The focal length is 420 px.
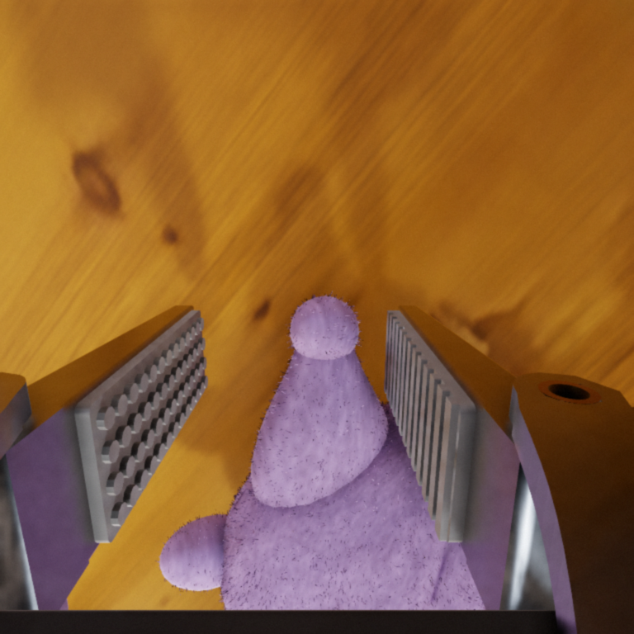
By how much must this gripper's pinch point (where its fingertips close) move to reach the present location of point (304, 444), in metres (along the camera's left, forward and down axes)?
(-0.002, -0.011, 0.021)

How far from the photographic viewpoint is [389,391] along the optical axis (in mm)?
104

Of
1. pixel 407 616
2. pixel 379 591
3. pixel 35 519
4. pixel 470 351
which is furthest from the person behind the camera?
pixel 379 591

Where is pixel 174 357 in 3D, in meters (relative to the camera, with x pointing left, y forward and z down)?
(0.028, 0.084, 0.008)

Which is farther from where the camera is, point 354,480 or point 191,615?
point 354,480

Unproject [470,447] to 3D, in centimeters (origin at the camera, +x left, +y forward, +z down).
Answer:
(-2.0, 5.6, 1.7)

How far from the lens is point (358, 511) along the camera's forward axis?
98mm

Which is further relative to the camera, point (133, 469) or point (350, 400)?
point (350, 400)

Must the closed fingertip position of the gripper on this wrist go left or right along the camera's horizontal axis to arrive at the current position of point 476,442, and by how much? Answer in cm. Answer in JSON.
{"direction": "right", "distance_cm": 2.6}

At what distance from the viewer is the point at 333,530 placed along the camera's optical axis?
98mm

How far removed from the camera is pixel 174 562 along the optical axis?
0.115 meters

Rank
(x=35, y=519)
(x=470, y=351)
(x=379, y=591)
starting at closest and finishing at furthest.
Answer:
(x=35, y=519)
(x=470, y=351)
(x=379, y=591)

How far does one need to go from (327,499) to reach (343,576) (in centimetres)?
1.7

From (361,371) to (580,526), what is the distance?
0.253 ft

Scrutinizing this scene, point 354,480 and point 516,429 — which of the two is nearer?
point 516,429

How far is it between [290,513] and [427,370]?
0.057m

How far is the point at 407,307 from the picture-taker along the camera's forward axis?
104 mm

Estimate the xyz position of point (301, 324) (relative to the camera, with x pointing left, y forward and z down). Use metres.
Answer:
(0.004, 0.096, 0.002)

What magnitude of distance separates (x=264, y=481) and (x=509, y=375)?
66mm

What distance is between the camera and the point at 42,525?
4.8cm

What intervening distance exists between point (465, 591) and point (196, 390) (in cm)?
7.9

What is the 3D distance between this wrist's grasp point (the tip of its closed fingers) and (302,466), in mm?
29

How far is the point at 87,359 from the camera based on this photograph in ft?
0.225

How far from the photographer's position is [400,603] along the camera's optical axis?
0.315 feet

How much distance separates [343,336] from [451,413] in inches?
1.67

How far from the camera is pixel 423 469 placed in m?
0.072
